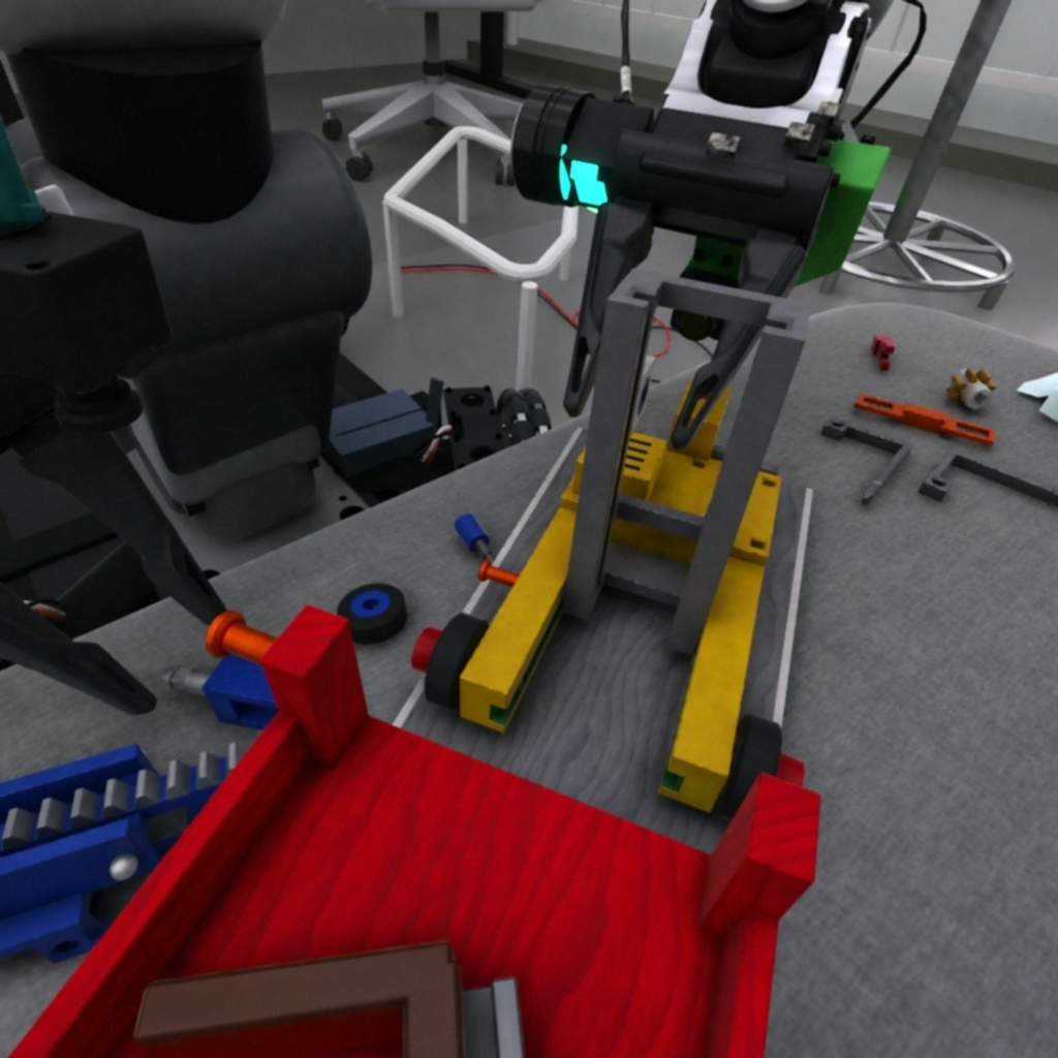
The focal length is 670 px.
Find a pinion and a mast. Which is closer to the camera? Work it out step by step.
Pinion: pixel (975, 398), depth ~ 39.8 cm
Mast: pixel (633, 573), depth ~ 24.5 cm
Compare the depths: 24.5 < 39.8
Closer to the camera: mast
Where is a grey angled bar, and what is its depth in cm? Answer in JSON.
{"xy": [836, 431], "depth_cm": 36.9}
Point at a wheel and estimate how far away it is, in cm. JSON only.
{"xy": [366, 605], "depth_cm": 26.1}
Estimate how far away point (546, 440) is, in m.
0.395
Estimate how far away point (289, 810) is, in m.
0.110
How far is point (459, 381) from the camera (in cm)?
108.6
